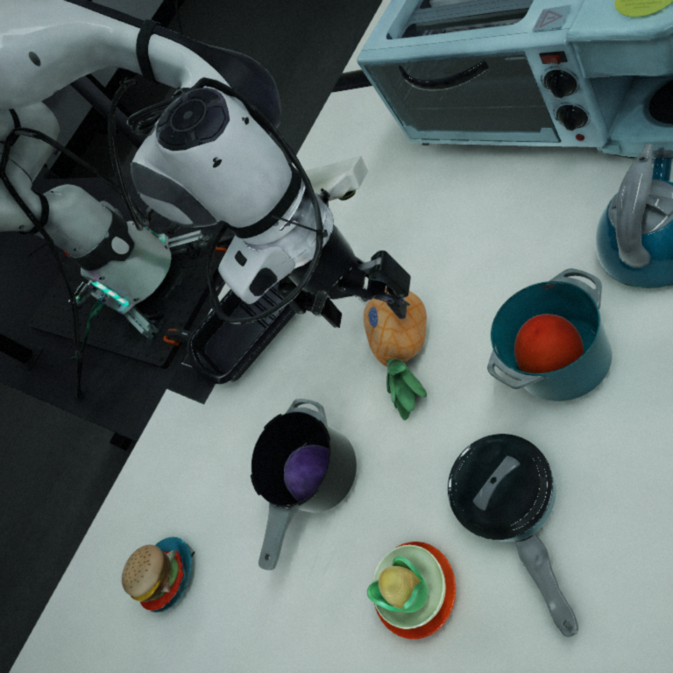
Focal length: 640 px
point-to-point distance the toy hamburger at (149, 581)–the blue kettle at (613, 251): 69 cm
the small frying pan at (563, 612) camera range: 59 cm
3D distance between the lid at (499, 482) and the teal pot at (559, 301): 22 cm
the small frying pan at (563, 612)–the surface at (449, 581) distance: 12 cm
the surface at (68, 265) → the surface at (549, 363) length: 128 cm
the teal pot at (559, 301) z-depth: 73 cm
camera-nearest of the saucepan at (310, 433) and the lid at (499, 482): The lid
